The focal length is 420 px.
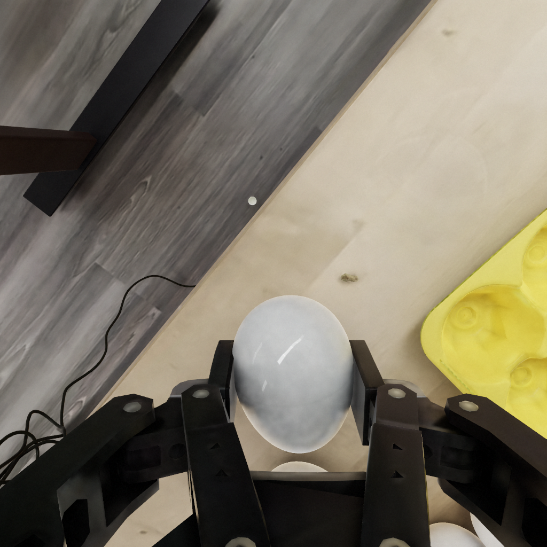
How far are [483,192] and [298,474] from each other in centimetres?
16.9

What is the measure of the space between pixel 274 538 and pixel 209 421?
0.04 m

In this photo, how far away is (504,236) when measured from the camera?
21.2 centimetres

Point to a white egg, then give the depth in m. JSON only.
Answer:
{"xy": [307, 341], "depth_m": 0.137}

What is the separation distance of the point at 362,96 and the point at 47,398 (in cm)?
140.1

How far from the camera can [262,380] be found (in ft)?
0.45

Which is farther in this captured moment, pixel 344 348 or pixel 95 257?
pixel 95 257

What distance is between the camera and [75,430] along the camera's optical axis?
107mm

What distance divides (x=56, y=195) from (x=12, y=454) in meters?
0.88

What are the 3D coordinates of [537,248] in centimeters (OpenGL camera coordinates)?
(13.1, 1.2, -21.1)

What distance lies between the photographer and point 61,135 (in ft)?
2.81

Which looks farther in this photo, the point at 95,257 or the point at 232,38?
the point at 95,257

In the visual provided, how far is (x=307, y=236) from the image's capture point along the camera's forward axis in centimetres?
21.3

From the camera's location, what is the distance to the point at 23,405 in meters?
1.30

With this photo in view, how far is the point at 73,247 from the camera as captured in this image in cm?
117.0

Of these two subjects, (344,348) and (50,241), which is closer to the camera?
(344,348)

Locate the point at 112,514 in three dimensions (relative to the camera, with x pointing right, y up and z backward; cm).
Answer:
(-4.2, -6.2, -10.9)

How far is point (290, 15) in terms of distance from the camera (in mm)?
1015
